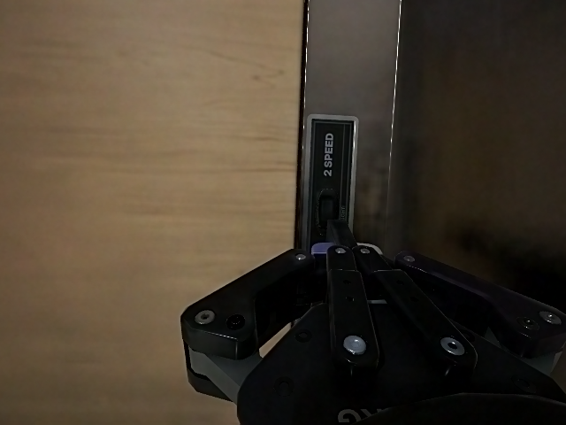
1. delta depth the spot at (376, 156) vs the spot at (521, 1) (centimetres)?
7.6 cm
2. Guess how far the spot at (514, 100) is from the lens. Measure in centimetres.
12.2 cm
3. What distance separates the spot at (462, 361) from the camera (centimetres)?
6.6 cm
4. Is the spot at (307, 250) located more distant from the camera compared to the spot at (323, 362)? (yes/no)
Yes
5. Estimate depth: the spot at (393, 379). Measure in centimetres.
6.9 cm
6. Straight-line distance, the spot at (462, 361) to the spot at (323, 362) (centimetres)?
3.4 cm
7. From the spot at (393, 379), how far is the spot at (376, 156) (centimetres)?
15.6 cm
